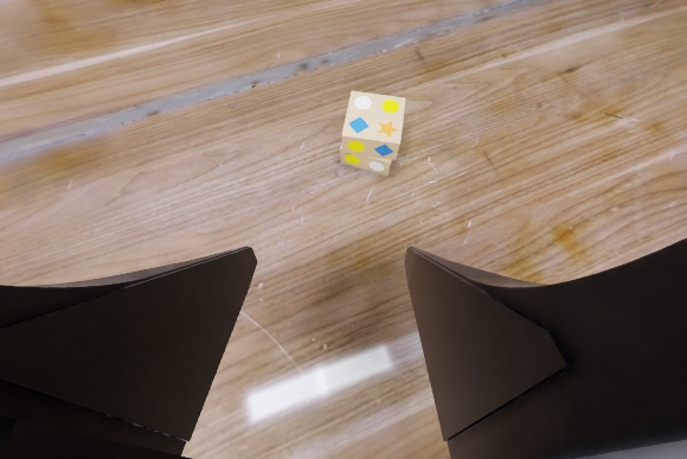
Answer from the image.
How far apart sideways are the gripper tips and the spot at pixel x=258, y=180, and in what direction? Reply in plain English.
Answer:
8 cm left to line up with the spot at pixel x=258, y=180.
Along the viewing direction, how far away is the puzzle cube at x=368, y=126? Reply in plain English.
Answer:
About 23 cm from the camera.
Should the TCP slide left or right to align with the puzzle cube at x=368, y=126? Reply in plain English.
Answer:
Right.
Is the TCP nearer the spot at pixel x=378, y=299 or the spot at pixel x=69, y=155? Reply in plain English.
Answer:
The spot at pixel x=378, y=299, it's closer.
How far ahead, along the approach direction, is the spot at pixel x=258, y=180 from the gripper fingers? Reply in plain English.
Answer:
Something like 13 cm.
